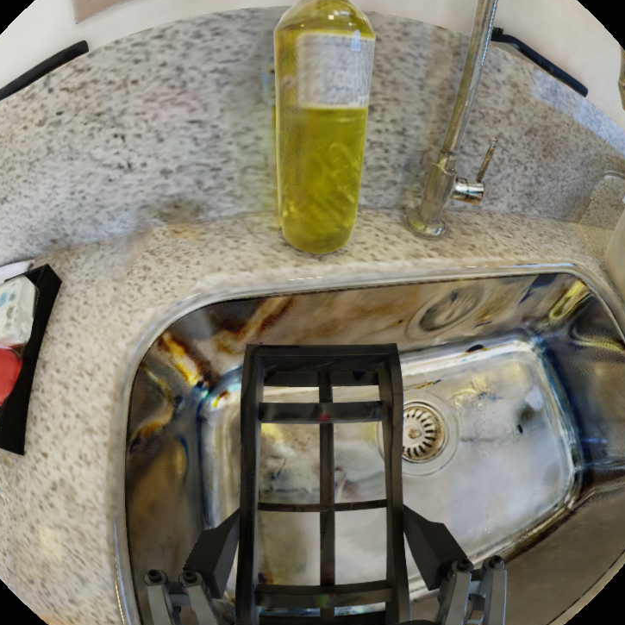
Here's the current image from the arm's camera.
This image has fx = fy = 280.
**Report the depth value at the yellow detergent bottle located at (334, 57). In inches, please.**
4.1in

**In terms of distance from the camera, does the small rounded container located at (16, 317) exceed the spot at (616, 265)? Yes or no?**
No

**Please report the distance between the lens and the steel tap lever located at (465, 185). In inches, please.**
8.2in

**What's the depth to the black tray located at (386, 371), in inches?**
6.0in

**From where this photo was taken, how far away is the steel tap spout located at (471, 77), in inches?**
5.1in

**In the actual world, the yellow detergent bottle located at (334, 57) is how far from the spot at (360, 68), in inches?**
0.7in

